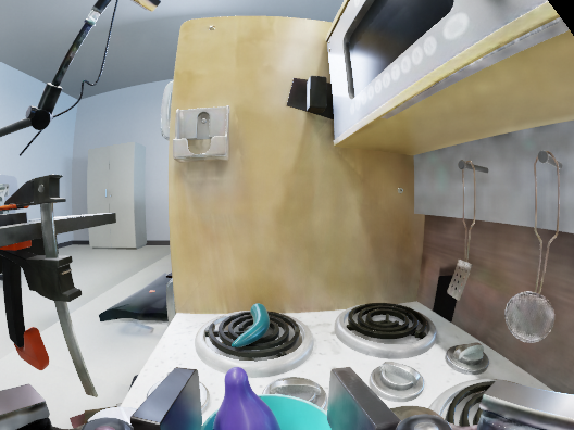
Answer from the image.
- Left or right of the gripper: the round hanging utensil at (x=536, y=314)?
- Right
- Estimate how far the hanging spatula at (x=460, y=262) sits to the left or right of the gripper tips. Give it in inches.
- Right 8.2 inches
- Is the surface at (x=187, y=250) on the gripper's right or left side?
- Left
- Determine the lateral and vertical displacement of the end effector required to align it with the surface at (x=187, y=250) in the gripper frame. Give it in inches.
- Left 4.0 inches, then up 2.1 inches
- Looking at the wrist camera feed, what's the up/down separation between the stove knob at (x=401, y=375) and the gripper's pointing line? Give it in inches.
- Down 2.3 inches
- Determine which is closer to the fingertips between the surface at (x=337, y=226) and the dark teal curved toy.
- The dark teal curved toy
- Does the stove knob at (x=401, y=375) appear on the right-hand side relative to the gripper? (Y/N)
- Y
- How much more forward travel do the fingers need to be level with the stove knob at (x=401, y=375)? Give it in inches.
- Approx. 4.1 inches
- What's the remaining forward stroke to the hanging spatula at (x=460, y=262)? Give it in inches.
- Approx. 5.3 inches
